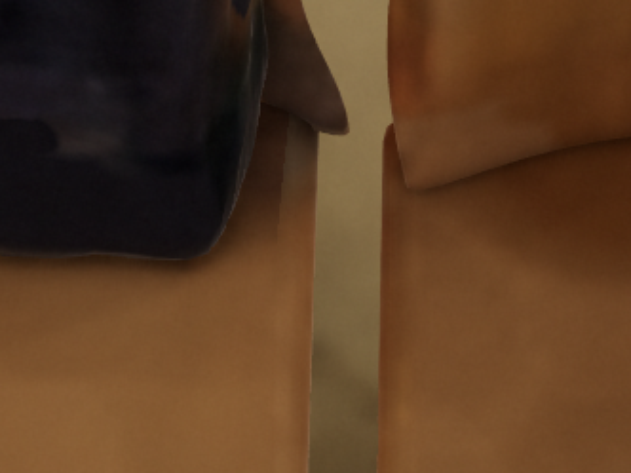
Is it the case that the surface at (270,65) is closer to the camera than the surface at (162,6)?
no
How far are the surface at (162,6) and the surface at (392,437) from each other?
Roughly 0.38 meters.
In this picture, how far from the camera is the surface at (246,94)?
1.80 meters.
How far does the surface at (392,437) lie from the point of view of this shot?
Roughly 1.81 meters.
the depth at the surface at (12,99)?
Maybe 1.71 meters.
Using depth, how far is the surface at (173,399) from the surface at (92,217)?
About 0.15 meters, straight-line.
